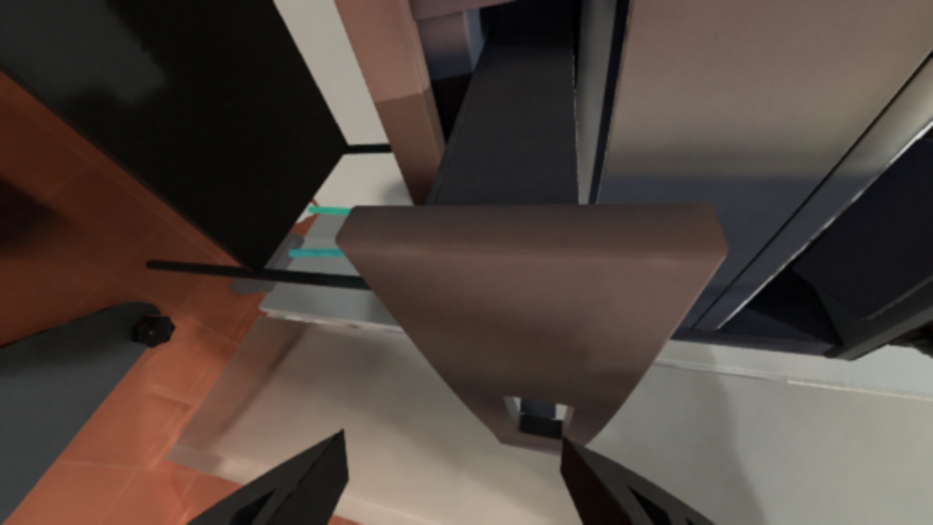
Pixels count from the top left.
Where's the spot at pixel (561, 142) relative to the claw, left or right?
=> right
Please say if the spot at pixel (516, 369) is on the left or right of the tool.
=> right
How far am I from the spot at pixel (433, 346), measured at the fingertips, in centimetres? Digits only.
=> 3.0
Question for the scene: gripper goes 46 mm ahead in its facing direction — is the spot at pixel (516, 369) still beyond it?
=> no
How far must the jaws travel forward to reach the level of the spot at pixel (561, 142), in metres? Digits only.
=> 0.052
